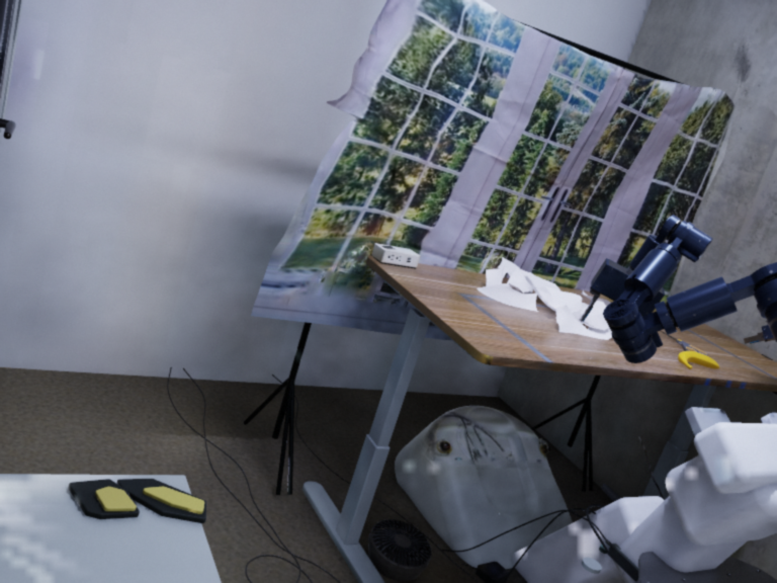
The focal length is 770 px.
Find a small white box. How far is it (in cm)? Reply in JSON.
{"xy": [381, 251], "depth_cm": 245.3}
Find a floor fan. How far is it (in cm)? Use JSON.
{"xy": [393, 551], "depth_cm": 238.7}
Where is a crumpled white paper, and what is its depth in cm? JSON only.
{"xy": [598, 328], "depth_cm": 242.8}
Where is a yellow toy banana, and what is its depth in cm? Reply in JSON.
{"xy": [690, 357], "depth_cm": 241.2}
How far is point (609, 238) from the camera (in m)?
2.961
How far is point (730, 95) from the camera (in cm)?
314.6
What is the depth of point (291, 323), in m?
3.461
